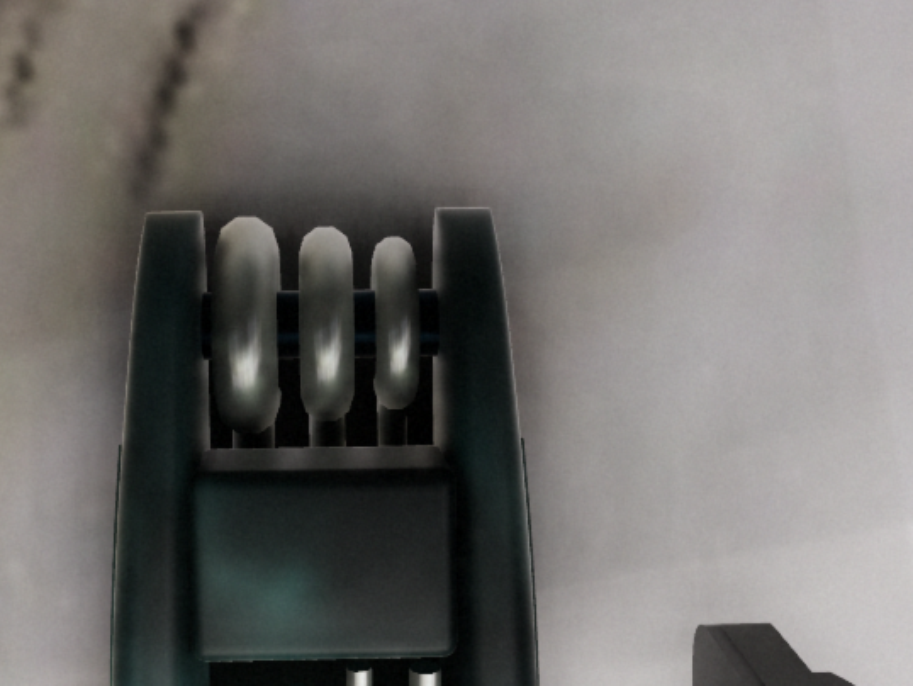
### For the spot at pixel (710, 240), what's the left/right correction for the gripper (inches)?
1.6 inches to the right or so.

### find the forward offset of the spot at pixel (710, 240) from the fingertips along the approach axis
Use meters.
0.015 meters more.

